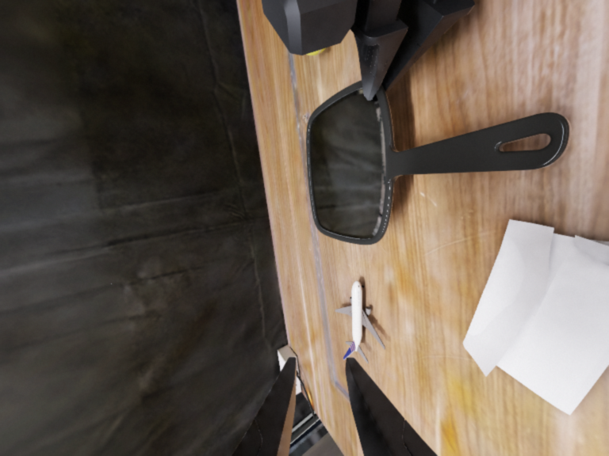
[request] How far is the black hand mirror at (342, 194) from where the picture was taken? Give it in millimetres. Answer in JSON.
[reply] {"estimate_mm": 267}
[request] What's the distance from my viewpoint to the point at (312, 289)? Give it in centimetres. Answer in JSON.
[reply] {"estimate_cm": 51.1}
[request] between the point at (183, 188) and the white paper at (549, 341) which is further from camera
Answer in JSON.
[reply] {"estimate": "point at (183, 188)"}
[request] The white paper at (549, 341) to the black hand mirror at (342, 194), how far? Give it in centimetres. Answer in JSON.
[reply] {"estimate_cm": 22.7}
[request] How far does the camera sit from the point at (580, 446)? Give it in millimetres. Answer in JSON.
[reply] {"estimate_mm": 166}
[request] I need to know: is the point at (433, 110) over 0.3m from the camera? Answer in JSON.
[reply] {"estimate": false}
